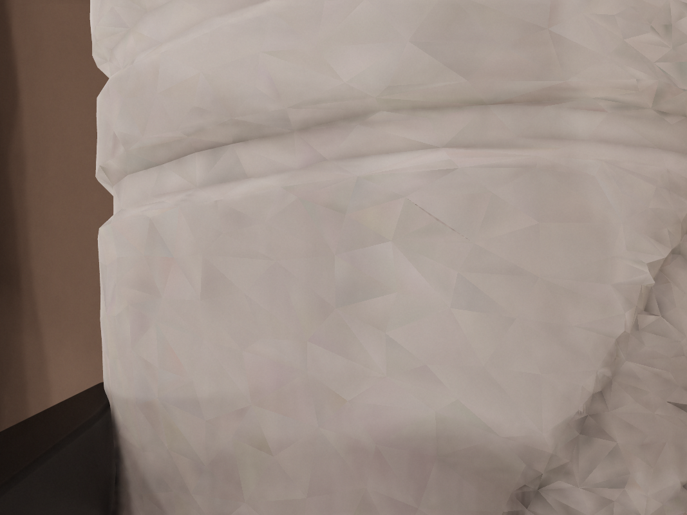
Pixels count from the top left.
Depth reading at the spot at [276, 329]? [centimetres]
7.7
Depth of the spot at [504, 270] from the viewer? [centimetres]
7.5
Estimate the camera's range to the spot at [575, 445]. [centimetres]
7.6
